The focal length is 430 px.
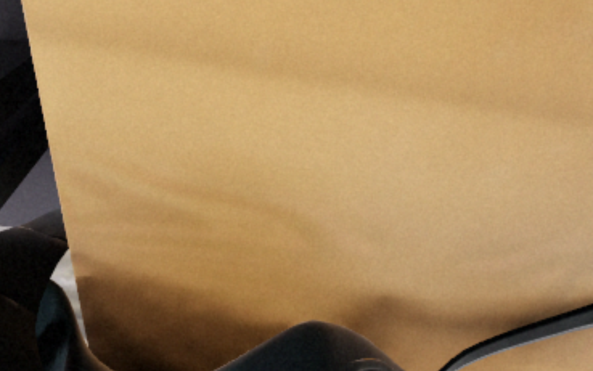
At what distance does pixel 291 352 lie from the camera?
0.16 meters

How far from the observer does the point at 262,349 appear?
159 mm

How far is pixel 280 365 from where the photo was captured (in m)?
0.15

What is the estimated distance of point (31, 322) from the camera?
6.68 inches

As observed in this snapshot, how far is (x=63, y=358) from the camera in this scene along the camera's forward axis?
0.17 metres

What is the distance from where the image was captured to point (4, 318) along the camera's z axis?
15.7 cm

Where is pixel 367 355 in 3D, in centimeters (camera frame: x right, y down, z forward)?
(3.0, 7.7, 19.3)

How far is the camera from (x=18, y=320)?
163 millimetres

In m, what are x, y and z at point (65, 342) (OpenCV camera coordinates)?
(-0.106, 0.073, 0.176)

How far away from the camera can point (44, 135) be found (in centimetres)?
62.1

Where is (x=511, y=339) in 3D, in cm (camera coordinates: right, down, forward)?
(12.4, 9.3, 26.8)

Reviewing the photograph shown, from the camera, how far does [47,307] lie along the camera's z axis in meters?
0.19
